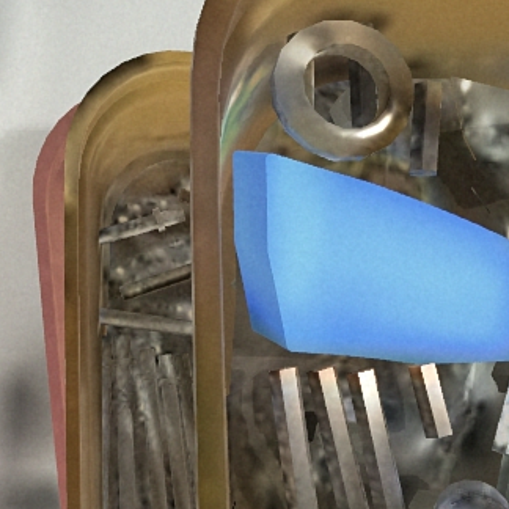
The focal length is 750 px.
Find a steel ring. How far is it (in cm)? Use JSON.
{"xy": [283, 96], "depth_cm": 11.0}
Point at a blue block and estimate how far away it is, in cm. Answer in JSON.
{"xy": [404, 258], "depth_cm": 11.9}
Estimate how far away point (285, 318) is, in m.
0.115
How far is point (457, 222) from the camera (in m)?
0.121
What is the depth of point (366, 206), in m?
0.118
